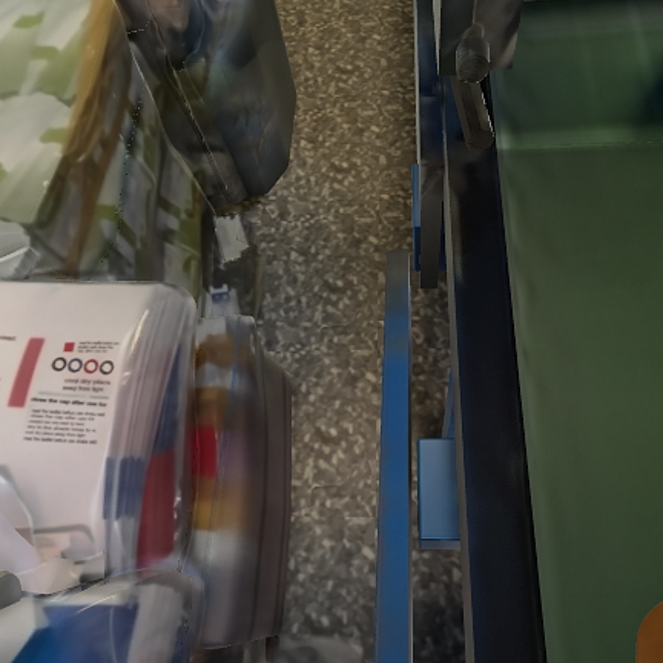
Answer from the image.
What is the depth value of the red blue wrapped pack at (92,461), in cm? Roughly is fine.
That's 54 centimetres.
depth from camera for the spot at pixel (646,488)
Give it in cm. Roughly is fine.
Close to 19 centimetres.
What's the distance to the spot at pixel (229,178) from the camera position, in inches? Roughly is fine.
46 inches or so.
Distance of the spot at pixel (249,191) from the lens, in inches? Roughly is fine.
It's roughly 48 inches from the lens.
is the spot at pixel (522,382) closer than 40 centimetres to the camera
Yes
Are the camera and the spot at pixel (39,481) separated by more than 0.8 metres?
No
